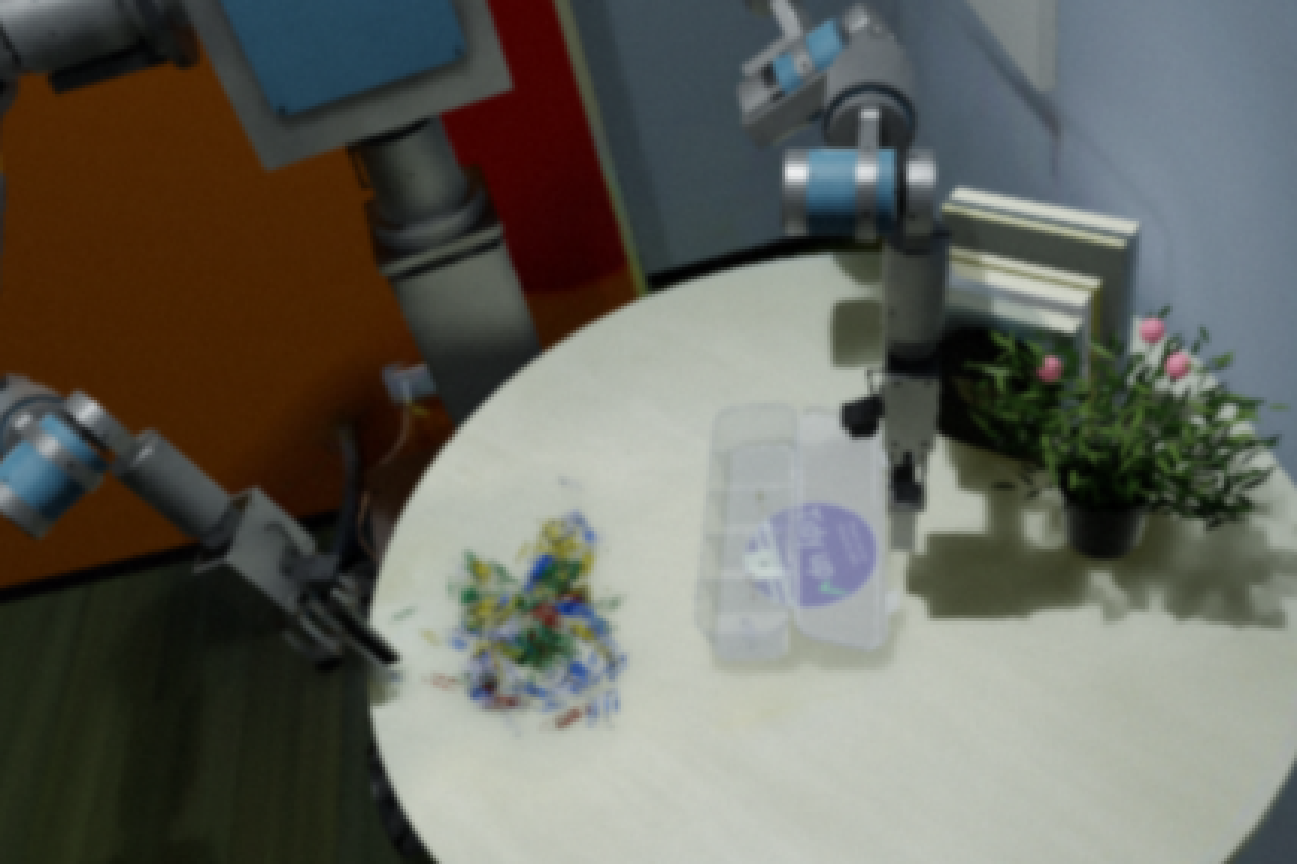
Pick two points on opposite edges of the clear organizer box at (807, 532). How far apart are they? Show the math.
Actual span ≈ 17.2 cm
Opposite edges: (703, 532), (884, 532)
Span in pixels = 884 - 703 = 181 px
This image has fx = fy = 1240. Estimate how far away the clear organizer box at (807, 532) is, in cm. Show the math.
Depth = focal length × actual span / span in pixels = 1240 × 17.2 / 181 = 117.8 cm
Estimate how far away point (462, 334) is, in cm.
148.8
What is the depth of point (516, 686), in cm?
114.2
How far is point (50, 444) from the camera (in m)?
0.917
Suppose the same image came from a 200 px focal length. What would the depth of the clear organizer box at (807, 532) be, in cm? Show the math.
Depth = focal length × actual span / span in pixels = 200 × 17.2 / 181 = 19.0 cm
